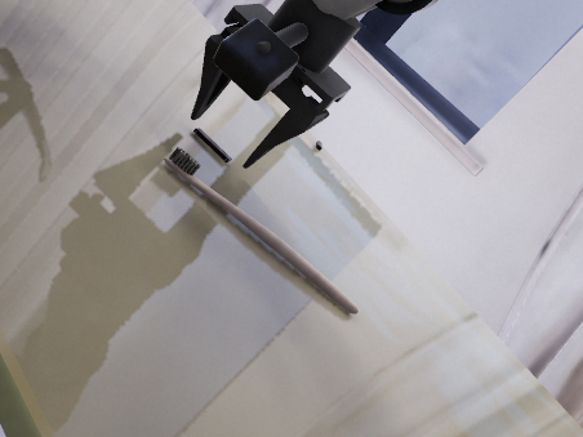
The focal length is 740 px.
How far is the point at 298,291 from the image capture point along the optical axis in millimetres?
495

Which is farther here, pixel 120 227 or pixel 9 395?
pixel 120 227

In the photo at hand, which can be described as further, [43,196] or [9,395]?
[43,196]

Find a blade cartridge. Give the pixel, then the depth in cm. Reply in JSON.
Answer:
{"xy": [225, 155], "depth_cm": 61.5}

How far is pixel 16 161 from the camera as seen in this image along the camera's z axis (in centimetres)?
34.1

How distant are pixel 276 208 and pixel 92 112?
20.1cm

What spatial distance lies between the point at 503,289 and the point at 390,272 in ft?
3.374

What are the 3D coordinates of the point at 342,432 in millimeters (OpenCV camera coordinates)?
(26, 108, 372)

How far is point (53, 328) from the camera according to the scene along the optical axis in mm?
262

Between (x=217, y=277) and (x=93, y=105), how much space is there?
0.158m

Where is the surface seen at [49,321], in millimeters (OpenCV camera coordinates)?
(-87, 37, 264)

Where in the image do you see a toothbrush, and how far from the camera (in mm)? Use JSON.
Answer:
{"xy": [174, 160], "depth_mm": 492}

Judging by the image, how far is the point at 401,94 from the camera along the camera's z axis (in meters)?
1.924

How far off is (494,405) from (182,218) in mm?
359

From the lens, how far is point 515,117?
1770mm

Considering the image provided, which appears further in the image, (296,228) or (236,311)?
(296,228)

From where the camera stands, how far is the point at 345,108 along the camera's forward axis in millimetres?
2006

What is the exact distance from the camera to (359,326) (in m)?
0.534

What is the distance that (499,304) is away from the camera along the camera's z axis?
5.590 ft
